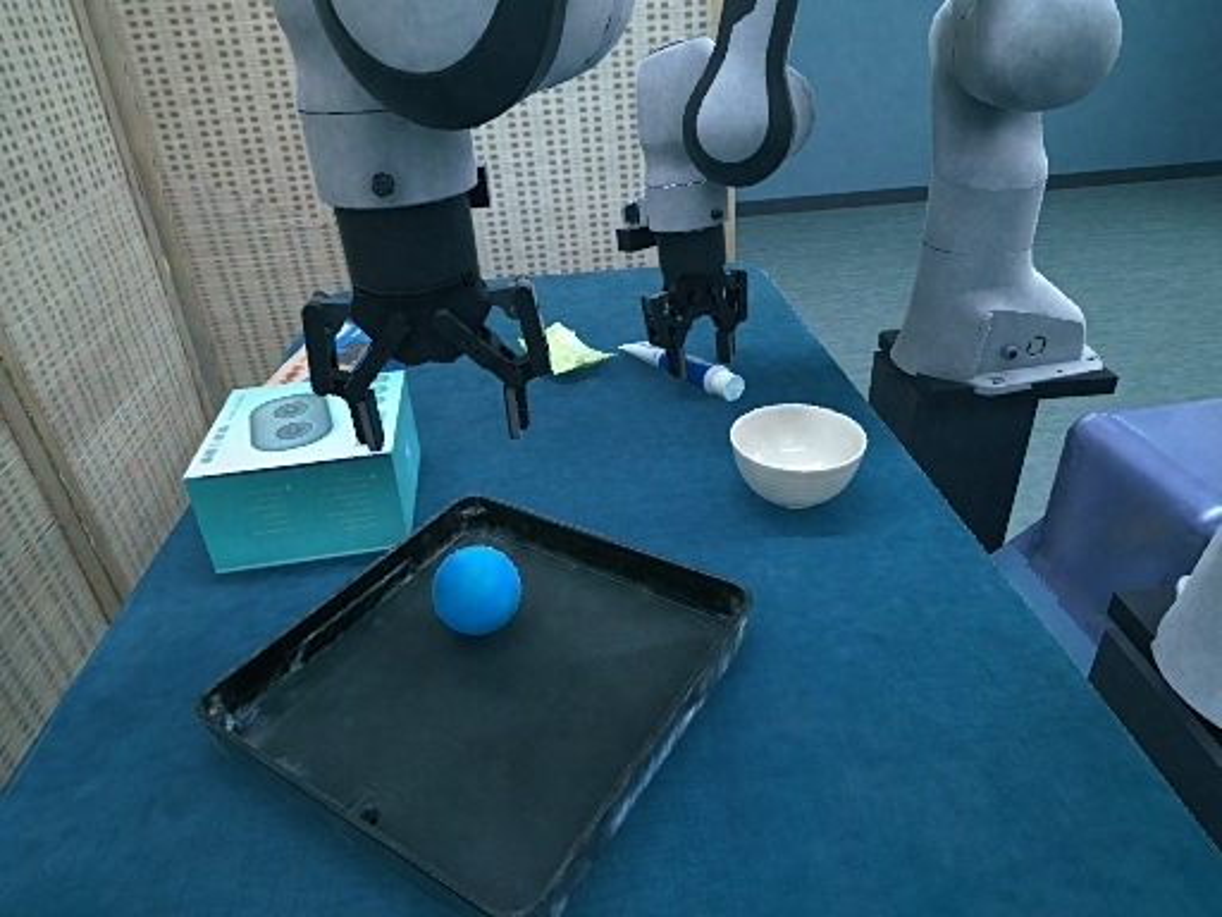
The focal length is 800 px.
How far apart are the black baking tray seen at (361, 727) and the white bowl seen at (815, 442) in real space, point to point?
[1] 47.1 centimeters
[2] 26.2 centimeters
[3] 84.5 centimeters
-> [1] 47.1 centimeters
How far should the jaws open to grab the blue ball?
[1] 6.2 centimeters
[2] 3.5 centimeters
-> [1] 6.2 centimeters
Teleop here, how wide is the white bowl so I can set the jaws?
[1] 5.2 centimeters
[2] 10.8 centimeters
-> [2] 10.8 centimeters
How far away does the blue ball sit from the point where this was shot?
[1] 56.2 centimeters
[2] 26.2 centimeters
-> [1] 56.2 centimeters
